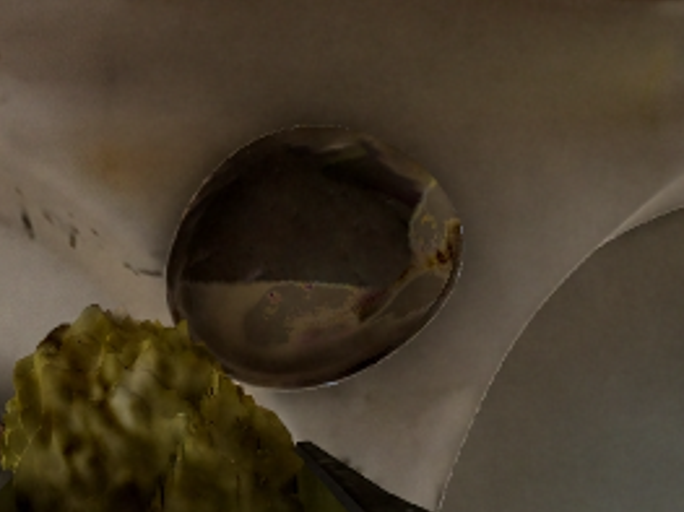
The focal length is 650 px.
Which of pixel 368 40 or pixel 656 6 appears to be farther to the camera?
pixel 656 6

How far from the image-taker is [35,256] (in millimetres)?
258

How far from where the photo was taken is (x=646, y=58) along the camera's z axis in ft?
0.87

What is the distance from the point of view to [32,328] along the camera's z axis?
253 millimetres

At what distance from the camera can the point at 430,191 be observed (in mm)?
225

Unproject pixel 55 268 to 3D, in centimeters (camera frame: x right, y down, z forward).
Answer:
(-12.5, 0.5, 26.0)

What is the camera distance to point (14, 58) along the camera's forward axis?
0.637 ft

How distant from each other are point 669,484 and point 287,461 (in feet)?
0.95

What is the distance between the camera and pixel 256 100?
23.0cm

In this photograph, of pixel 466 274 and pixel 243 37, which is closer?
pixel 243 37

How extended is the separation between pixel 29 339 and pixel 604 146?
0.775 ft

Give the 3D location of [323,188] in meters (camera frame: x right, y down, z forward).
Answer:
(-0.010, -0.023, 0.234)

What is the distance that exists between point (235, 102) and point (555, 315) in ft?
0.64

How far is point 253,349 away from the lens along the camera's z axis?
22.3cm

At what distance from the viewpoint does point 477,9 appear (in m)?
0.23

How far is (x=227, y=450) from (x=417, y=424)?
13.3cm

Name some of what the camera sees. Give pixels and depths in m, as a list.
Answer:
- yellow scrubber [152,427]: 0.119 m
- round container [308,268]: 0.230 m
